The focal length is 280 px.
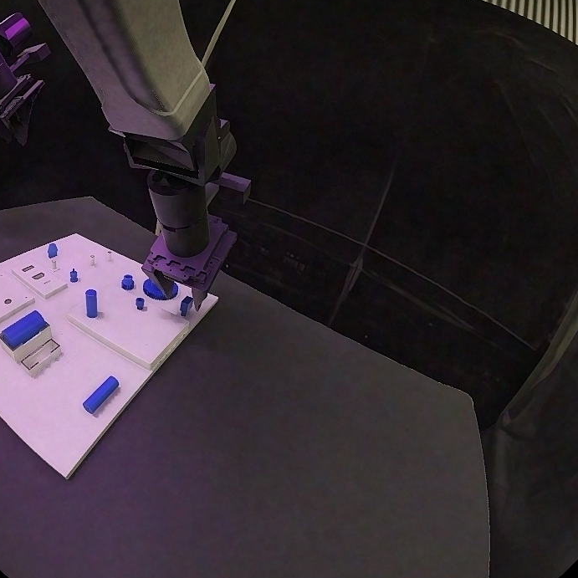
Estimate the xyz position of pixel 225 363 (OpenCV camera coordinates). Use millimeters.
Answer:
(-87, 103, 371)

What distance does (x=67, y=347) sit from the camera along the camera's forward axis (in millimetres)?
269

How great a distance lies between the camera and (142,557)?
0.421 ft

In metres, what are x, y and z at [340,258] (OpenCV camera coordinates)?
(0.183, -0.108, 0.977)

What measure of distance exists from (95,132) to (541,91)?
165.9cm

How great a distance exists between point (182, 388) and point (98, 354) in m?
0.116

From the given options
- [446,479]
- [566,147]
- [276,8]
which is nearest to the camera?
[446,479]

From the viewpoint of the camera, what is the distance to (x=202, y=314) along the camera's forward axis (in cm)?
43.7

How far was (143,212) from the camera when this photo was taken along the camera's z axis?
1109 mm

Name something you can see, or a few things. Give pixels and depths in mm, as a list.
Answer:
- large blue cylinder [17, 334]: 213 mm

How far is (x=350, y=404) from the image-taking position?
375 mm

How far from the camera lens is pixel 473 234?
0.768 metres

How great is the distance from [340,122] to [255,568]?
1.042 metres

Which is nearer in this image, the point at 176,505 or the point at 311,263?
the point at 176,505

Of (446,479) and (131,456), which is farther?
(446,479)

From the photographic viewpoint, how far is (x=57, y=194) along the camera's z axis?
862 millimetres

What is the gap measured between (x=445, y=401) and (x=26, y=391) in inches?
24.30

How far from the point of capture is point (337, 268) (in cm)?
99.3
